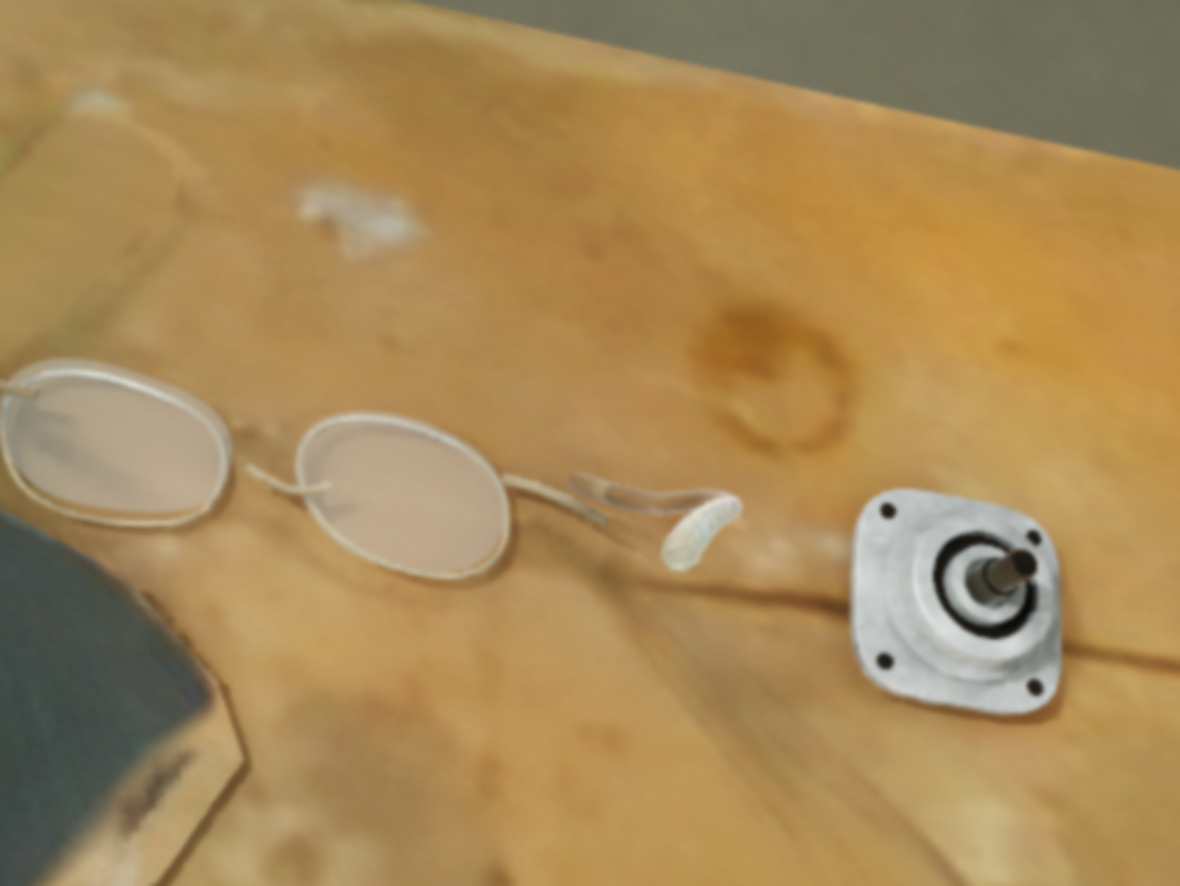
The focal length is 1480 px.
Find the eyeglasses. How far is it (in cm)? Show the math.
Pixel: (80, 433)
Edge pixels: (70, 517), (120, 368)
Size in the image = √((120 - 70)² + (517 - 368)²) = 157 px
Actual size ≈ 3.9 cm
Depth = focal length × actual size / size in the image = 1480 × 3.9 / 157 = 36.8 cm
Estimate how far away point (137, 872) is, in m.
0.326
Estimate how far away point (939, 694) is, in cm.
36.8
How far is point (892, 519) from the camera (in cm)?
38.0
